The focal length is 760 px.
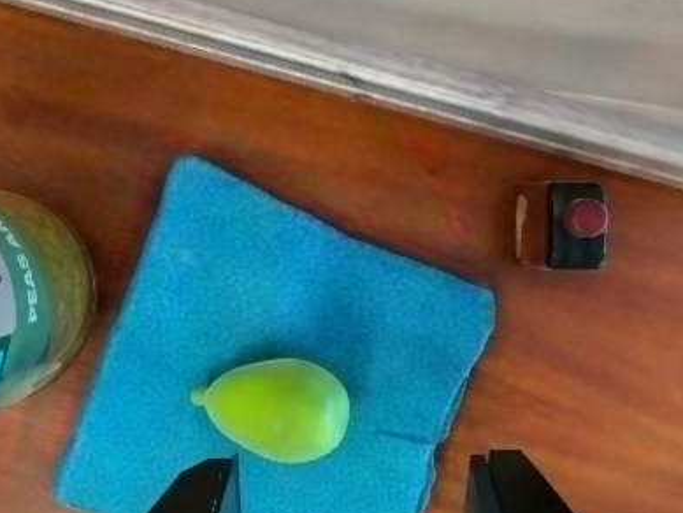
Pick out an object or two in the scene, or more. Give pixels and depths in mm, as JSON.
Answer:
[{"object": "lime-green toy", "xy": [297, 411], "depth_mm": 198}, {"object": "small black bottle", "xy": [546, 199], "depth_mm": 192}]

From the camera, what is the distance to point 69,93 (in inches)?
9.19

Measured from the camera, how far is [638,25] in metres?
0.127

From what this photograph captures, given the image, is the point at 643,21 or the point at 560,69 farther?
the point at 560,69

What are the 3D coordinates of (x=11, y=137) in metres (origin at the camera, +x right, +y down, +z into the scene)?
(-0.103, -0.037, 0.234)

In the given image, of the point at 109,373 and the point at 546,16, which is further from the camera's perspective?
the point at 109,373

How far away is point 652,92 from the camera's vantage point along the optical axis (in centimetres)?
16.2

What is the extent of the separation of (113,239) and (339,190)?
72mm

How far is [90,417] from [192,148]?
8.6 centimetres

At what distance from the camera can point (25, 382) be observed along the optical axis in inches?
7.90

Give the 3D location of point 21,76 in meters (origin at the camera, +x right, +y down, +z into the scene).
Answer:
(-0.100, -0.056, 0.234)

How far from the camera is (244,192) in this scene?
22.6 cm

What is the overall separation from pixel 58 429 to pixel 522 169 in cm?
16.4

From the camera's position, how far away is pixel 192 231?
0.228 m

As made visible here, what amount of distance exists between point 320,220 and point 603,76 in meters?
0.101

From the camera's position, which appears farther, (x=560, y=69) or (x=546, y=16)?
(x=560, y=69)

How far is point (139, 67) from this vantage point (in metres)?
0.233

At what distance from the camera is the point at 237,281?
0.228 m
